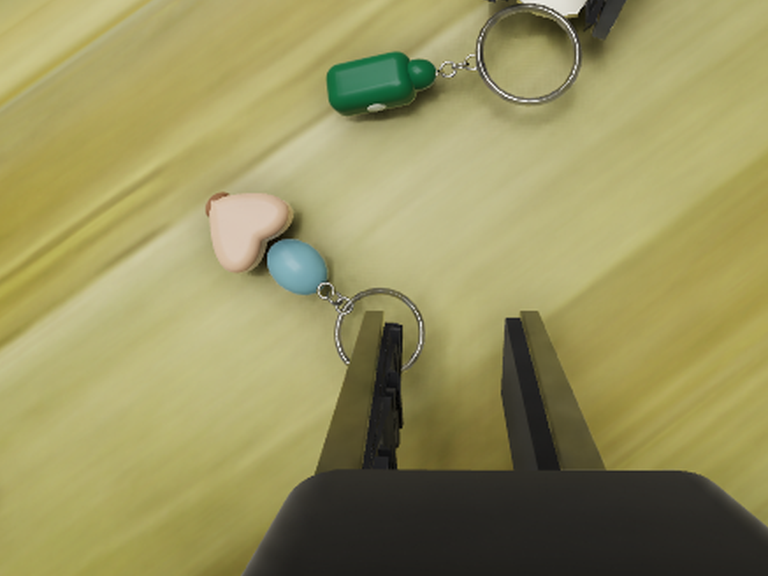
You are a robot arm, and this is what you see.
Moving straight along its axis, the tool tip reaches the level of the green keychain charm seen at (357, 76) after 5.1cm.
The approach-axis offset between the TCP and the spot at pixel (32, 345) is 3.1cm.
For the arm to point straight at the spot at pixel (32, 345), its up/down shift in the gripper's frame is 1.8cm down.
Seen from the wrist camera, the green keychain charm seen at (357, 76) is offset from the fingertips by 2.3cm left.
